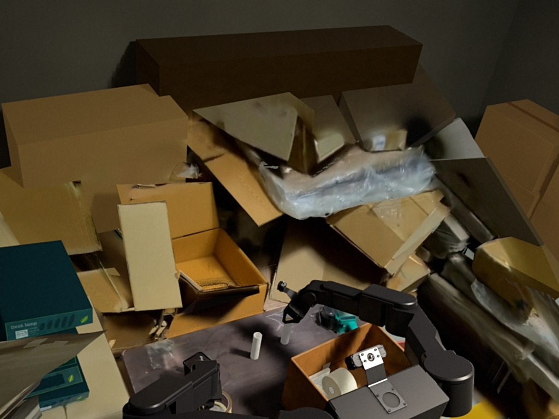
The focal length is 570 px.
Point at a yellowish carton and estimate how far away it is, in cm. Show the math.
Pixel: (503, 259)
Endpoints: (500, 296), (536, 245)
Span in the image = √((536 - 500)² + (296 - 245)²) = 62 px
Real span ≈ 28.5 cm
Depth = focal length × real span / span in the image = 570 × 28.5 / 62 = 262.0 cm
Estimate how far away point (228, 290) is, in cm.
225.8
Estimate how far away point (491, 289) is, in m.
2.714
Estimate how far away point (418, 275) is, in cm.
302.9
